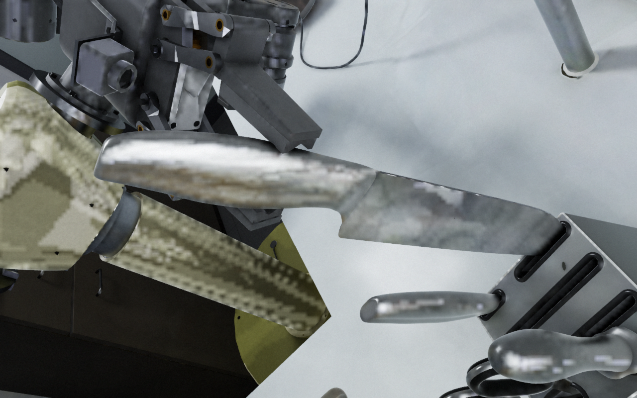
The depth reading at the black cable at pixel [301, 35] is 1095 millimeters.
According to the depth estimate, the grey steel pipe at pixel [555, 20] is 532 millimeters from the camera.
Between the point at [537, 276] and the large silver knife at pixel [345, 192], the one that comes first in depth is the large silver knife at pixel [345, 192].
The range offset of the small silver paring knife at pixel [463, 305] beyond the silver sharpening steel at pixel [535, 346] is 106 millimeters.
